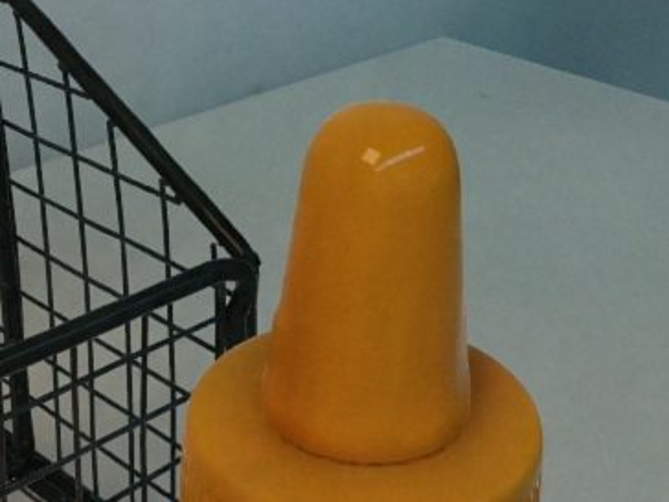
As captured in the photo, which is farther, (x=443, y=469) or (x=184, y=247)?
(x=184, y=247)

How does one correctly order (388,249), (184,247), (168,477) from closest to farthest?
(388,249) → (168,477) → (184,247)

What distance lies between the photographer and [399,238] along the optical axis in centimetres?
8.5

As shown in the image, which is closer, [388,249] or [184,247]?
[388,249]

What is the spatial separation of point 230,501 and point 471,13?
672 mm

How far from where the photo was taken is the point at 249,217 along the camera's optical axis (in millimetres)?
484

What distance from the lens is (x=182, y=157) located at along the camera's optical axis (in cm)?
53.6

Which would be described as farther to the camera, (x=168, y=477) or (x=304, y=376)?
(x=168, y=477)

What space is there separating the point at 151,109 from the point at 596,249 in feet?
0.72

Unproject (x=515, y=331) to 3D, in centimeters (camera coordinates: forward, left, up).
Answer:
(41.4, -6.3, -2.8)

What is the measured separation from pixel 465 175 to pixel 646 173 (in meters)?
0.09

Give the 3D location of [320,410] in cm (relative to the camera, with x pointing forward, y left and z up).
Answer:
(9.1, 0.1, -1.2)

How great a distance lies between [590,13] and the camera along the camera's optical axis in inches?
33.48

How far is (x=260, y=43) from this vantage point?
0.60 m

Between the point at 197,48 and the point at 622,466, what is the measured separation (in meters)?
0.31

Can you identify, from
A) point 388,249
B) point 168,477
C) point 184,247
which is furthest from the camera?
point 184,247

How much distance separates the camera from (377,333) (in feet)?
0.29

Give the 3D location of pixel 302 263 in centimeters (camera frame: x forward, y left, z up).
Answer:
(8.9, 0.2, -0.1)

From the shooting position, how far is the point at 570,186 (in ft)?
1.73

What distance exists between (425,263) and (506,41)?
2.335 feet

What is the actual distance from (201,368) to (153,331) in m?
0.03

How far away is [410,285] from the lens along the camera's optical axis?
0.09 meters

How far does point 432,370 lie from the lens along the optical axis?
9.1 cm
